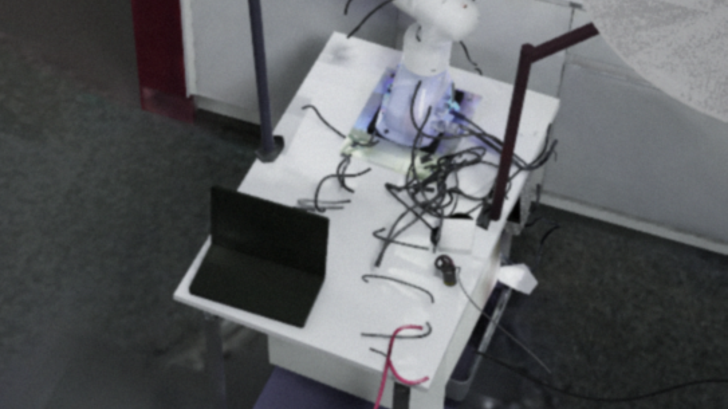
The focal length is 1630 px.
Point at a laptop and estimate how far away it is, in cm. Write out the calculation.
Pixel: (266, 235)
Opposite edges: (210, 242), (325, 276)
Apparent size = sqrt((325 - 210)**2 + (276 - 242)**2) = 120 px
Actual size ~ 27.3 cm
Distance = focal length * actual size / apparent size = 1630 * 27.3 / 120 = 370.8 cm
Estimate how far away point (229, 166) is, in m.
4.803
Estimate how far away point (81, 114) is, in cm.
494.0
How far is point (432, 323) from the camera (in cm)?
352.1
